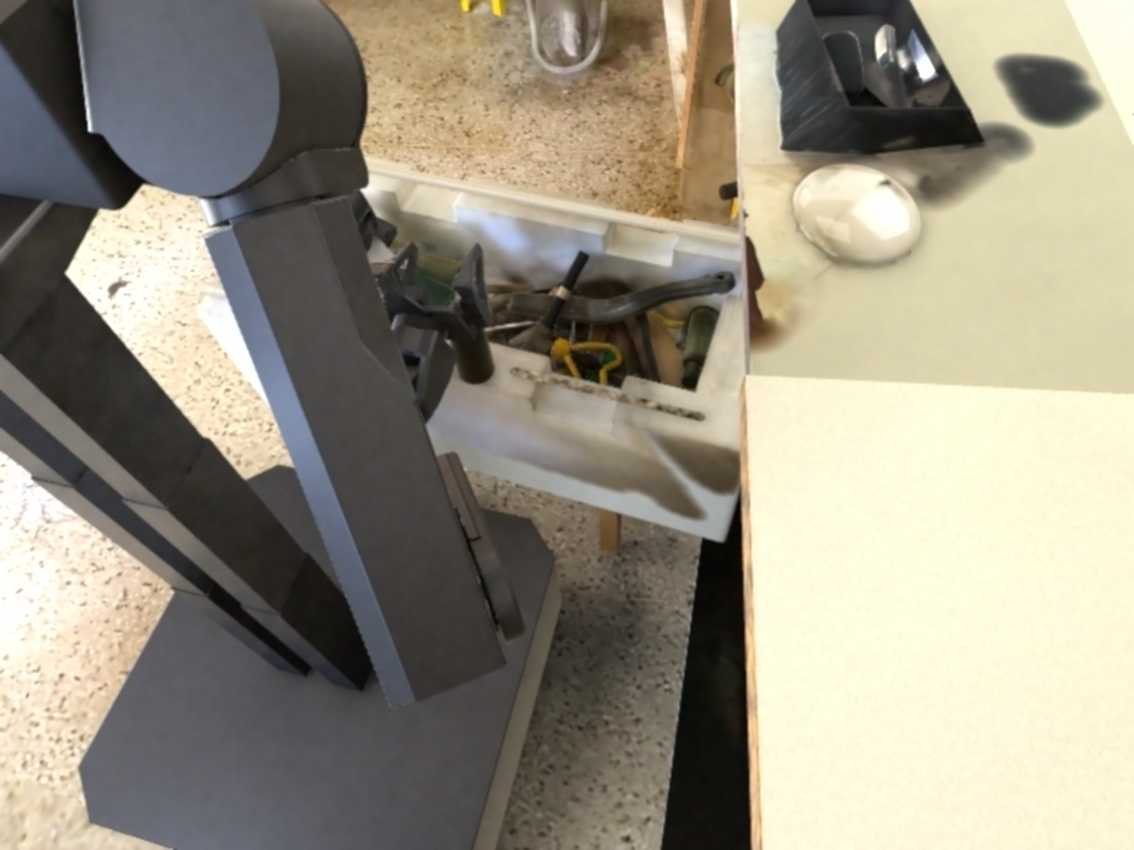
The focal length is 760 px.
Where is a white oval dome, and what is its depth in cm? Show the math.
Pixel: (871, 220)
Edges: (798, 185), (913, 243)
Size in pixels = √((913 − 798)² + (243 − 185)²) = 129 px
True size ≈ 12.4 cm
Distance from the camera = focal length × true size / size in pixels = 760 × 12.4 / 129 = 73.1 cm
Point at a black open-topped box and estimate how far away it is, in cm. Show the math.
Pixel: (839, 49)
Edges: (775, 77), (952, 77)
Size in pixels = 952 − 775 = 177 px
True size ≈ 18.4 cm
Distance from the camera = focal length × true size / size in pixels = 760 × 18.4 / 177 = 79.0 cm
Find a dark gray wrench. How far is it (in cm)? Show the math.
Pixel: (724, 282)
Edges: (559, 314), (735, 286)
Size in pixels = √((735 − 559)² + (314 − 286)²) = 178 px
True size ≈ 25.8 cm
Distance from the camera = focal length × true size / size in pixels = 760 × 25.8 / 178 = 110.2 cm
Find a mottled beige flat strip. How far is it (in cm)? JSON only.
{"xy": [660, 406], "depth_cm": 92.0}
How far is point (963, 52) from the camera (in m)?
0.890
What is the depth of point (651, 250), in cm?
111.8
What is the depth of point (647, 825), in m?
1.272
